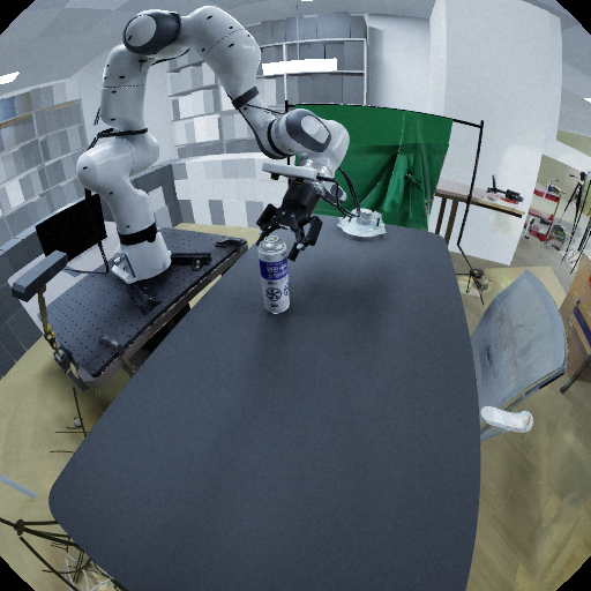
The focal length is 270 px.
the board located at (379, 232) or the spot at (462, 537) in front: spot at (462, 537)
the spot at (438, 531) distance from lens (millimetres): 247
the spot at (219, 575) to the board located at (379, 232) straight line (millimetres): 1030
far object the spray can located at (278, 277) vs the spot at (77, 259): spot at (77, 259)
